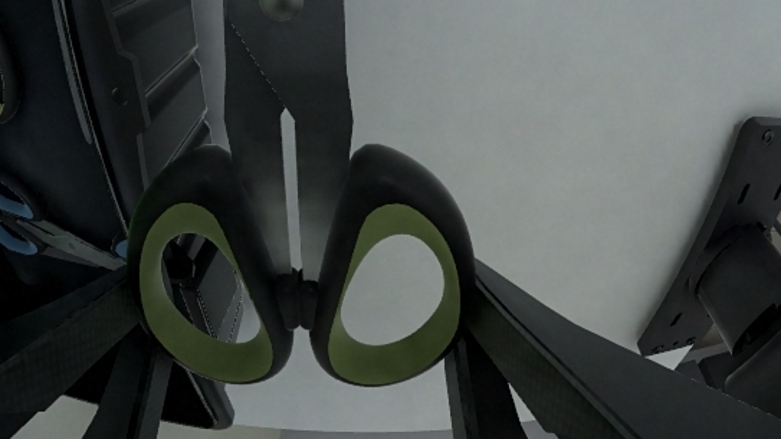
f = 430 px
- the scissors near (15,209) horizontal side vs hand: left
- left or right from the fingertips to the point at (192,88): left
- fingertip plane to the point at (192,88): 9.1 cm
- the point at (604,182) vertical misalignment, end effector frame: down by 3.3 cm
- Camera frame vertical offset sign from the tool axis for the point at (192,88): up
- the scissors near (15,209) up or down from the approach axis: down
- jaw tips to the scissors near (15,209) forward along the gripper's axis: 11.1 cm
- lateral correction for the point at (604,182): right
